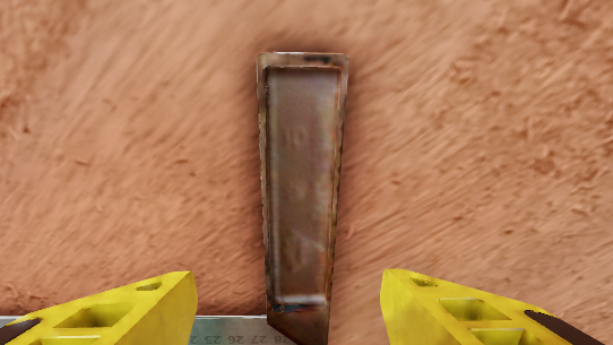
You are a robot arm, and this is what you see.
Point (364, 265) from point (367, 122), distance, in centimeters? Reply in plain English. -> About 6.0cm, straight-line.
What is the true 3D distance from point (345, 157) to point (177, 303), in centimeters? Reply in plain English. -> Just about 6.7cm.
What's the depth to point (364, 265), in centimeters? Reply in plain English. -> Looks like 12.3cm.
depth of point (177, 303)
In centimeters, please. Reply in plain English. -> Somewhere near 7.8cm.
